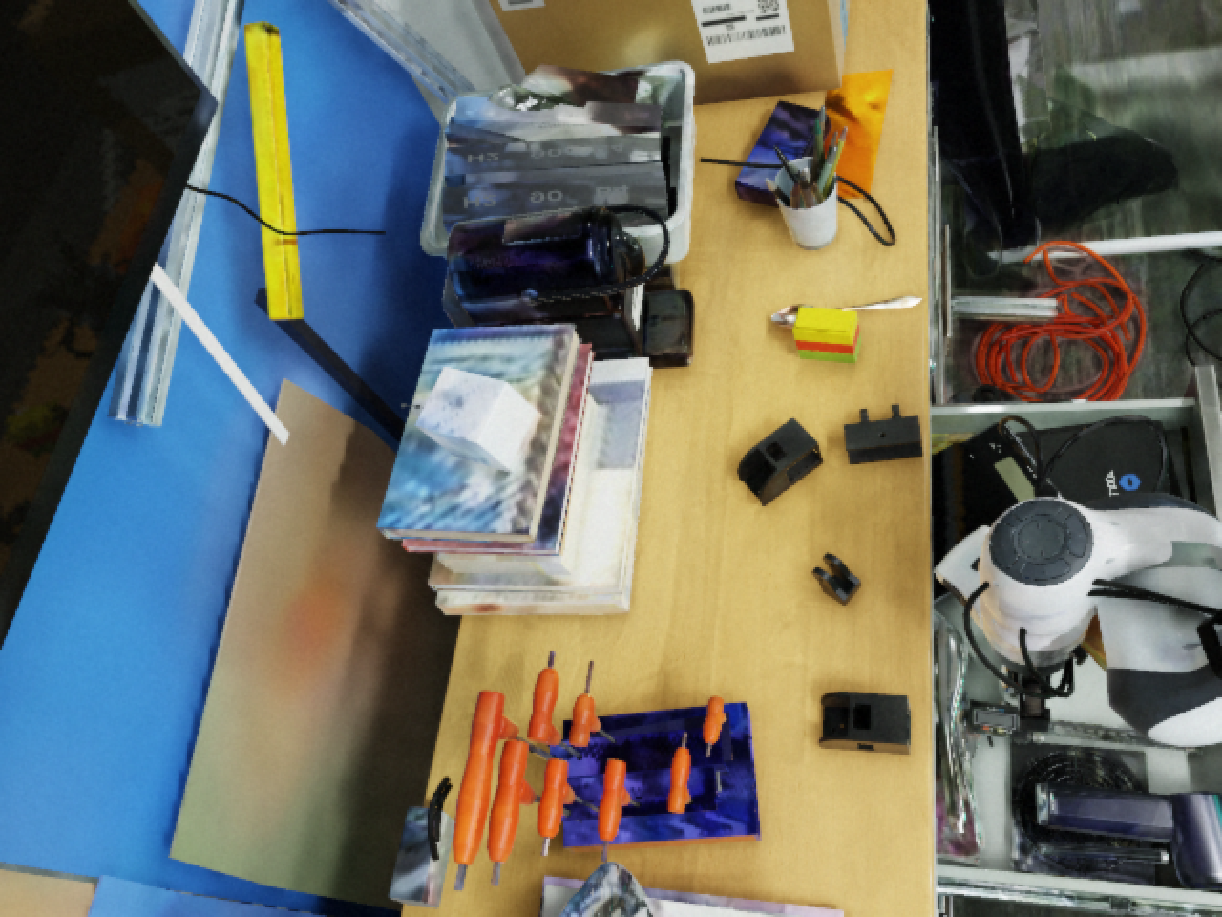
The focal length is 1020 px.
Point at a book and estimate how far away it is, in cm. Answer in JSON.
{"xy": [535, 369], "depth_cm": 106.4}
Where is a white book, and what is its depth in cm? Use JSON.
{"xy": [615, 480], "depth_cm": 110.1}
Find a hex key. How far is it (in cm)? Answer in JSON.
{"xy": [585, 707], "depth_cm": 87.4}
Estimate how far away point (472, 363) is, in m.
1.09
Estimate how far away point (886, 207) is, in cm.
124.0
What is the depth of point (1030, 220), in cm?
215.0
